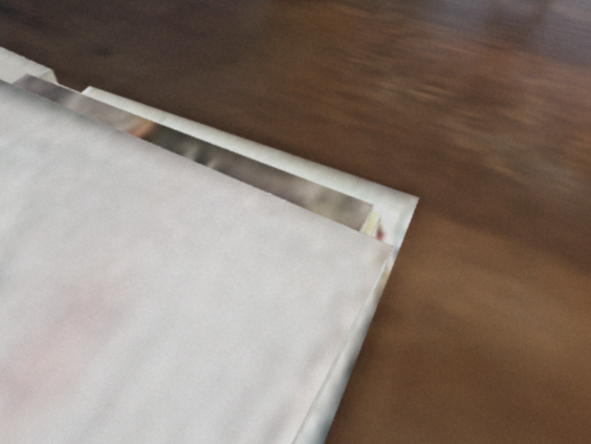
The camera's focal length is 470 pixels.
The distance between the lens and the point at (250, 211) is 18 cm.
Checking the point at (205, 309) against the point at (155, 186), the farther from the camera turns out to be the point at (155, 186).
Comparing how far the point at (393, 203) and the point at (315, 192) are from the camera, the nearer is the point at (315, 192).
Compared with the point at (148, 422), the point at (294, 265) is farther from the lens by 4 cm.
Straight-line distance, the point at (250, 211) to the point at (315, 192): 4 cm.
